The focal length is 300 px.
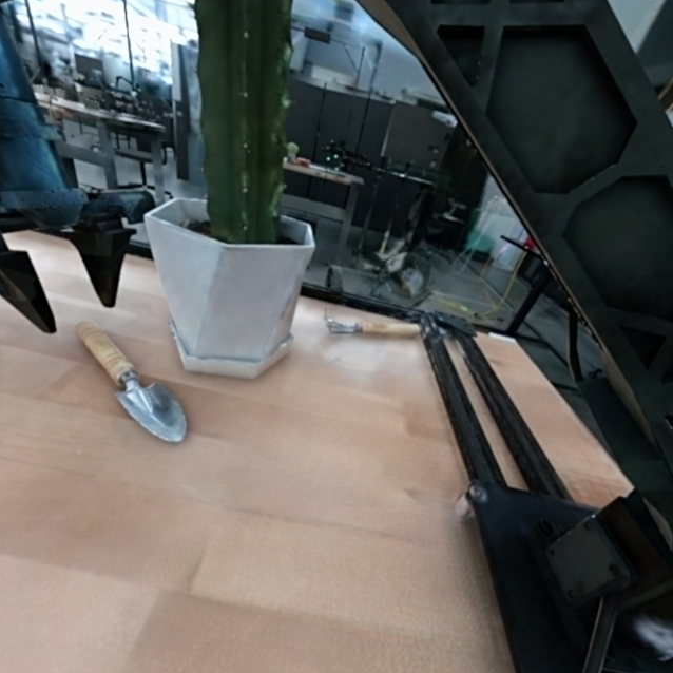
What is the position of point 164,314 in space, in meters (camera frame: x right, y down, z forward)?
(-0.207, -0.026, 0.356)

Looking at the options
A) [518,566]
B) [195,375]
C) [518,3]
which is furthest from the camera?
[195,375]

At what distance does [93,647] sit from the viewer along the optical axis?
0.440ft

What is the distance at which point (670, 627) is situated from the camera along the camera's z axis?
130 mm

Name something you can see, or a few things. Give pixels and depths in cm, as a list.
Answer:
- hand rake (357,327): 41.5 cm
- white plant pot (214,281): 22.2 cm
- hand trowel (143,408): 23.8 cm
- green cactus (238,191): 22.8 cm

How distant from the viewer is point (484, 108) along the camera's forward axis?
8.8 cm

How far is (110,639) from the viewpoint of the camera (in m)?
0.137

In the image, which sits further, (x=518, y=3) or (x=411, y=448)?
(x=411, y=448)

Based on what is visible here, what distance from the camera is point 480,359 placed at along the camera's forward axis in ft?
1.336

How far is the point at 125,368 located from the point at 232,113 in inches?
8.49

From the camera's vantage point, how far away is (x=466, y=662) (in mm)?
158

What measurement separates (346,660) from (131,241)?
0.557 meters

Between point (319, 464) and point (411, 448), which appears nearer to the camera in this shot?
point (319, 464)

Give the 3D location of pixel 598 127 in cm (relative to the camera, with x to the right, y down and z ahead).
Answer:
(7.3, -5.8, 8.3)

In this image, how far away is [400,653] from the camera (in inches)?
6.10

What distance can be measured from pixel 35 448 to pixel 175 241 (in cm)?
16.9

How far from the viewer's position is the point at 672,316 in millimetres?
94

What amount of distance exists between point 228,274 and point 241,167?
3.11 inches
